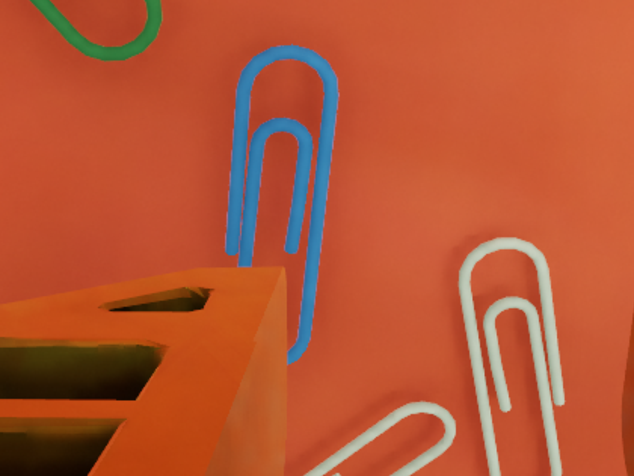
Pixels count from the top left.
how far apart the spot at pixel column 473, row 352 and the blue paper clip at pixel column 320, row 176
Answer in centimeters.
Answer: I get 2.6 centimeters.
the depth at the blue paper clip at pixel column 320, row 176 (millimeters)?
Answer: About 124 millimeters.
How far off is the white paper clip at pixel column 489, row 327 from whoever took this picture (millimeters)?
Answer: About 135 millimeters.
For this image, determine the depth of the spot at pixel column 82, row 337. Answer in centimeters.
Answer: That's 6.6 centimeters.
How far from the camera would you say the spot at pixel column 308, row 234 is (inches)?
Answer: Around 5.1 inches.
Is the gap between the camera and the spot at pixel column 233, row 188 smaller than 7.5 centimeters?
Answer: No.
